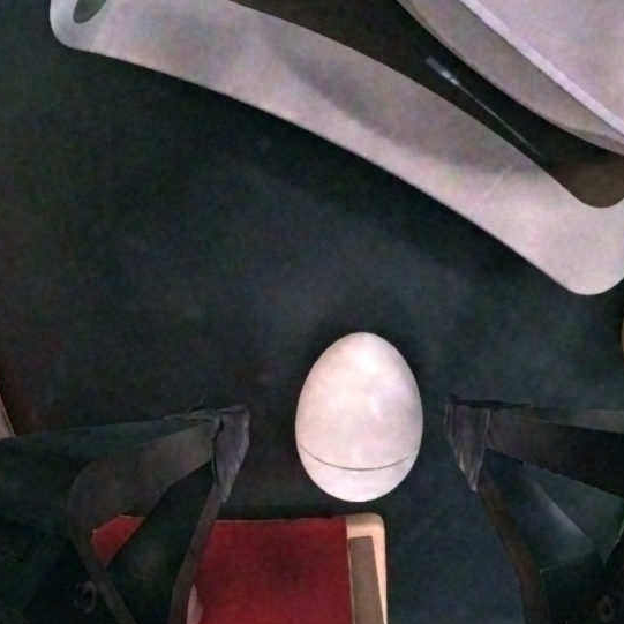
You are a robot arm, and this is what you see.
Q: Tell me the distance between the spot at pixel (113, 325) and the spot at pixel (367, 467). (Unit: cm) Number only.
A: 9.6
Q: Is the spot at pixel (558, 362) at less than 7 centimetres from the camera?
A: No.
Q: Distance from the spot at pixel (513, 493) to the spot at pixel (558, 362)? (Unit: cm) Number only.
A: 7.0
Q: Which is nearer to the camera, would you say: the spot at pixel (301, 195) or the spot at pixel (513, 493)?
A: spot at pixel (513, 493)
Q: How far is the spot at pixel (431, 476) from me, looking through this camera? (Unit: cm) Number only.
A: 13.9
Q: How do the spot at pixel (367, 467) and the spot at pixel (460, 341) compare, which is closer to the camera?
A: spot at pixel (367, 467)
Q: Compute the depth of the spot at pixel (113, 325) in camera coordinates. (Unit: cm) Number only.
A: 12.0
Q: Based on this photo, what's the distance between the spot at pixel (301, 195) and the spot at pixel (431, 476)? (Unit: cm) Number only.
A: 11.9
